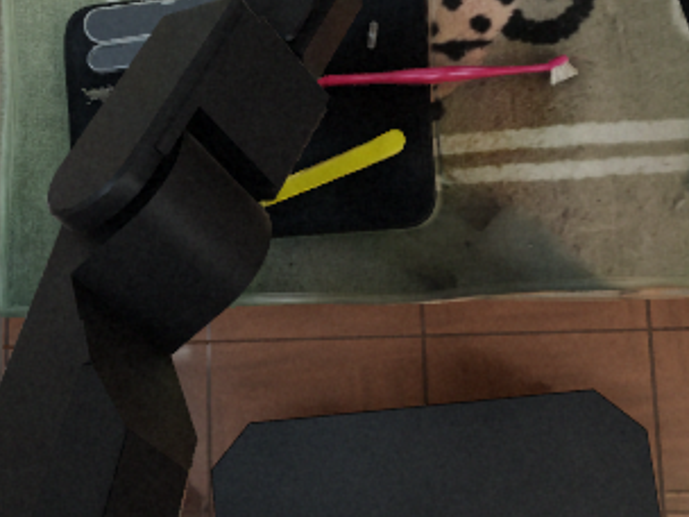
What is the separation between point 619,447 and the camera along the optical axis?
52.80 inches

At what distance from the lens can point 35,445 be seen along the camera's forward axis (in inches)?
17.28

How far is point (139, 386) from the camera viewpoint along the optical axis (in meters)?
0.49

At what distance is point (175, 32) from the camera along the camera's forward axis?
59.4 centimetres

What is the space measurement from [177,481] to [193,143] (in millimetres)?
199

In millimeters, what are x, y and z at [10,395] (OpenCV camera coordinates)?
(-170, 70, 481)

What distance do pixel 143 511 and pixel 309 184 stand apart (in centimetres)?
40.8

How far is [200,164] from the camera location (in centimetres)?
55.1

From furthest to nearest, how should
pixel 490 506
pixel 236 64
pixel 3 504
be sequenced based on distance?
1. pixel 490 506
2. pixel 236 64
3. pixel 3 504

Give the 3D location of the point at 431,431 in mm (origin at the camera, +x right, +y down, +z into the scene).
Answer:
(121, 242, 1361)

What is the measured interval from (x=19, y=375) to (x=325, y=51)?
0.30 metres

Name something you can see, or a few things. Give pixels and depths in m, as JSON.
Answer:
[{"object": "yellow nail file", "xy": [300, 184], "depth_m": 0.796}, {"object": "pink brush", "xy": [411, 75], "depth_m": 0.795}, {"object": "black mat", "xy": [377, 207], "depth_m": 0.793}]

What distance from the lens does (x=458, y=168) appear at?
0.80 metres

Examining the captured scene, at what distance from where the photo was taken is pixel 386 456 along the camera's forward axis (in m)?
1.36

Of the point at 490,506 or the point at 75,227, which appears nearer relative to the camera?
the point at 75,227

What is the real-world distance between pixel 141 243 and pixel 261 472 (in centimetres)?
89.3

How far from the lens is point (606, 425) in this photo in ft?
4.42

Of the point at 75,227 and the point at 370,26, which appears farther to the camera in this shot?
the point at 370,26
